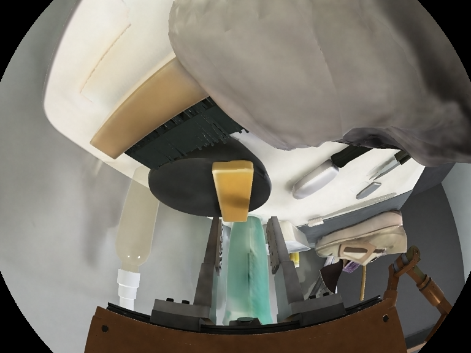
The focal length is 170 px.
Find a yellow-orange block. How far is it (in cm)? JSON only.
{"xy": [232, 179], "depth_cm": 10.2}
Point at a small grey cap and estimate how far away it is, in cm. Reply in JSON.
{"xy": [369, 190], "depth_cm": 20.3}
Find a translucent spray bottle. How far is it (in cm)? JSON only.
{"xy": [135, 231], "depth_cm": 12.9}
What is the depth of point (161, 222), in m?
0.213
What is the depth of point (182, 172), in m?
0.107
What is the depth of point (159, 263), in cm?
18.7
